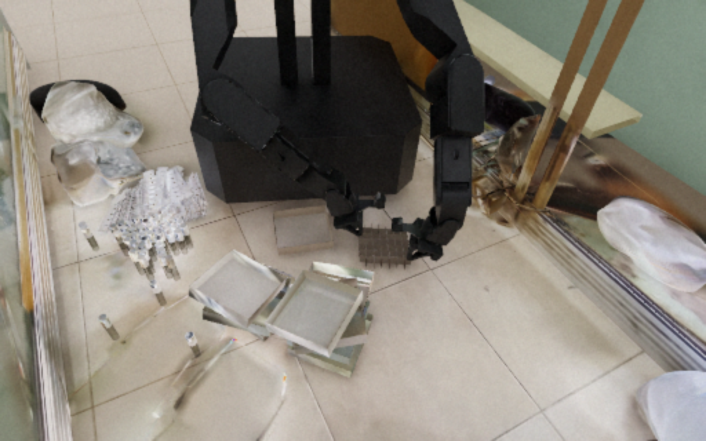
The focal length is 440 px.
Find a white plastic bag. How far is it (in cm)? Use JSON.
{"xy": [648, 226], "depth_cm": 101.9}
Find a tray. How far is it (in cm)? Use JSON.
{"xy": [330, 308], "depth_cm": 89.9}
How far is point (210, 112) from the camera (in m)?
0.915
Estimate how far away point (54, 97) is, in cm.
124.4
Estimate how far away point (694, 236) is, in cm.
100.2
